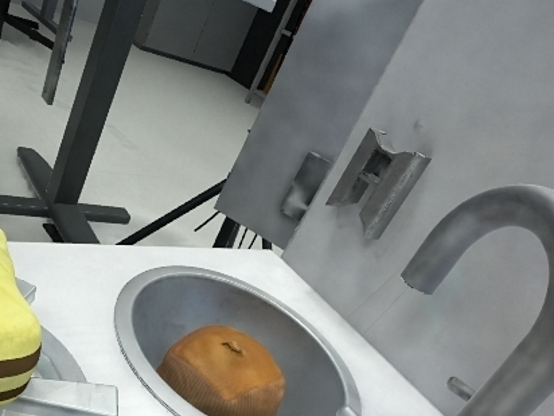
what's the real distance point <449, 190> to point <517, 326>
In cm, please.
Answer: 9.6 centimeters
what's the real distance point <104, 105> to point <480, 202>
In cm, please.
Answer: 101.1 centimeters
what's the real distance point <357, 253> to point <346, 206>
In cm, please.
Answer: 3.9 centimeters
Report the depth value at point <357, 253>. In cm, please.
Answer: 42.9 centimeters
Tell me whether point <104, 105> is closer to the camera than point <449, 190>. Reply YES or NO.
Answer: NO
